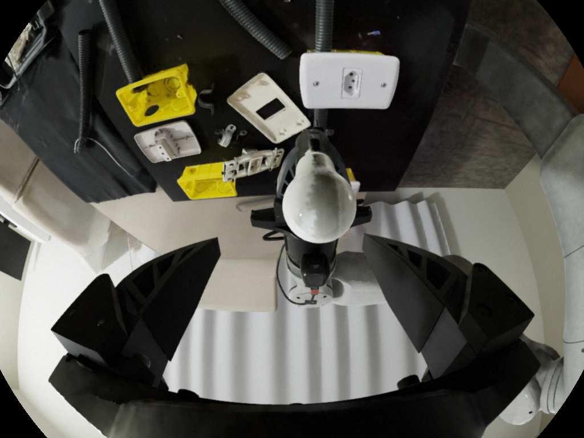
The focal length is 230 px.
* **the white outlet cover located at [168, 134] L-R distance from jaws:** Left by 206 millimetres.
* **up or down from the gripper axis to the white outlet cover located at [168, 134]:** Up.
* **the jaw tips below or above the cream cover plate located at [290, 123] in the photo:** Below.
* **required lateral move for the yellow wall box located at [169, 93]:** Left.
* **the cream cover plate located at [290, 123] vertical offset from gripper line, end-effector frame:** Up by 73 millimetres.
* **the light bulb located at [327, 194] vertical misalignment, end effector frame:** Up by 23 millimetres.
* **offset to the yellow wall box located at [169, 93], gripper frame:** Left by 178 millimetres, up by 133 millimetres and forward by 216 millimetres.
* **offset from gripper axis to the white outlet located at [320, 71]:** Right by 35 millimetres and up by 134 millimetres.
